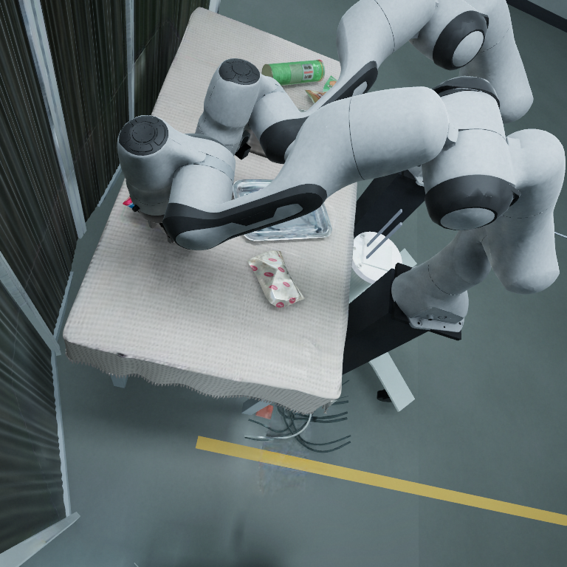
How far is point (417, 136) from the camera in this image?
0.48m

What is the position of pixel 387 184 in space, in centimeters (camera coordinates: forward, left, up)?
(136.6, -35.3, 33.6)

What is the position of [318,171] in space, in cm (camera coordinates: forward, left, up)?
(53.1, -4.6, 14.7)

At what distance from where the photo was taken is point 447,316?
104.3cm

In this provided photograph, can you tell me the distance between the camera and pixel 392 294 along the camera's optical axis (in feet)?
3.53

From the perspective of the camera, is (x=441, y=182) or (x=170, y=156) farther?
(x=170, y=156)

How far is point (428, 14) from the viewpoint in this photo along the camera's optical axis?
2.442ft

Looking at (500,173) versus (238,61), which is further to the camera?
(238,61)

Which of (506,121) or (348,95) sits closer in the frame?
(348,95)

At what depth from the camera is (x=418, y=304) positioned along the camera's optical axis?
101.4cm

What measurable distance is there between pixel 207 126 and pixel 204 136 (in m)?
0.13

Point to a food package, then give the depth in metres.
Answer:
[274, 289], 0.946 metres

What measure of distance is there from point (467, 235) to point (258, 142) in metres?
0.59

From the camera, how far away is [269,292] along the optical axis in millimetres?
946

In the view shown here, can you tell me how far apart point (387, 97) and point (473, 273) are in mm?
527

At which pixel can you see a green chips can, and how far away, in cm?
(290, 77), 126.4 cm

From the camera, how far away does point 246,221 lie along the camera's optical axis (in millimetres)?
582

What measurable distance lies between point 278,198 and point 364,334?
76.3 centimetres

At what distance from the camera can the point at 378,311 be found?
3.685ft
